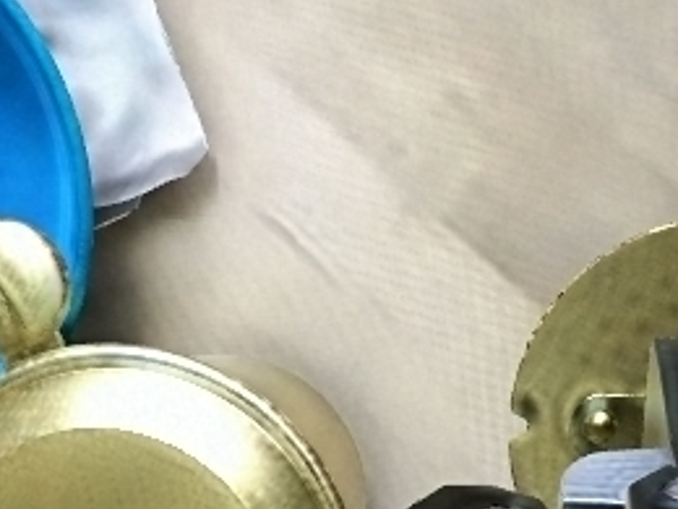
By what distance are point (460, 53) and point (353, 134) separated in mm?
26

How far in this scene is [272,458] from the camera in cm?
20.5

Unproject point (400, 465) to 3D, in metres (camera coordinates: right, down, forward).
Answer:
(0.012, 0.042, 0.267)

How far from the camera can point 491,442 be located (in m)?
0.264

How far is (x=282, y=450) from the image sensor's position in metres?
0.206

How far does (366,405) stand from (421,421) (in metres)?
0.011

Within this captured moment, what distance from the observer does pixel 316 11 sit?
0.863ft

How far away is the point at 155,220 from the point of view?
0.894 ft

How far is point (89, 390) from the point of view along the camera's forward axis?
209 mm

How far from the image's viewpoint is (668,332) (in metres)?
0.183

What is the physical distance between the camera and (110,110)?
268mm

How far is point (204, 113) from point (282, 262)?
33 millimetres

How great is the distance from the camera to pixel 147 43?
0.262 meters

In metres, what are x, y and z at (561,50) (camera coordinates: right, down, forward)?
(0.042, -0.039, 0.255)

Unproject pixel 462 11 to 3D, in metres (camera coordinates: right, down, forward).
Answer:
(0.024, -0.046, 0.258)

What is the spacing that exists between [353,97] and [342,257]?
31 mm
